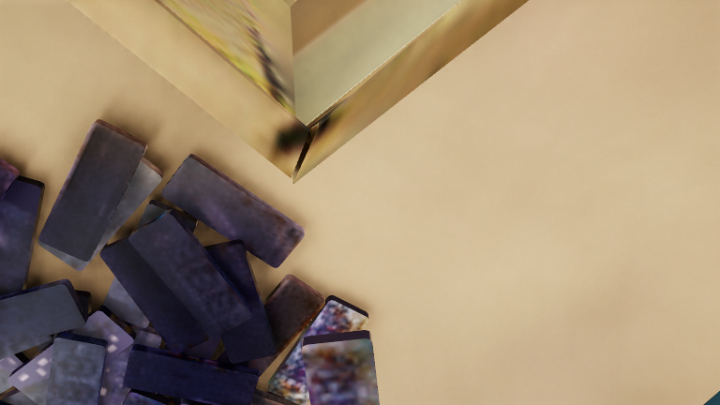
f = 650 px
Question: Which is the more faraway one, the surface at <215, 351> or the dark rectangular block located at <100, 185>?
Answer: the surface at <215, 351>

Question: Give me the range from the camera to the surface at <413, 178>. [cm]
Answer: 13.0 centimetres

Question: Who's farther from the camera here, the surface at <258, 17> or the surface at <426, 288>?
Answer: the surface at <426, 288>

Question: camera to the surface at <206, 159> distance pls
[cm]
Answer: 12.6 centimetres

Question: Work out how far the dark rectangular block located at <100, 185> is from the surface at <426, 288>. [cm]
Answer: 6.9 centimetres

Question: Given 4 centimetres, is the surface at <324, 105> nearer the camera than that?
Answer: no

